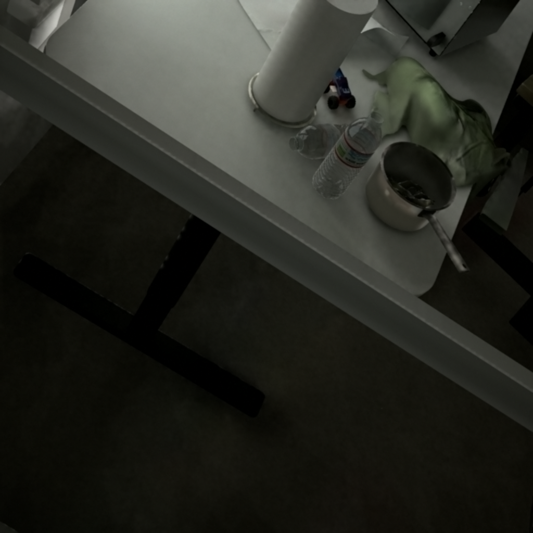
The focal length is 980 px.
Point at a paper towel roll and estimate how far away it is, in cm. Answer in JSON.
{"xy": [325, 34], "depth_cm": 162.2}
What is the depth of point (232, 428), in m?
2.29
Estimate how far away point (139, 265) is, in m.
2.44
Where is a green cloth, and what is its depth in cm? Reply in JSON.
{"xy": [469, 156], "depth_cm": 192.9}
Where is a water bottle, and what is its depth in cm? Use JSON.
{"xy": [353, 141], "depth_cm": 163.2}
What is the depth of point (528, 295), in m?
2.94
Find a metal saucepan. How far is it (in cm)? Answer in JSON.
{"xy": [387, 203], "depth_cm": 173.3}
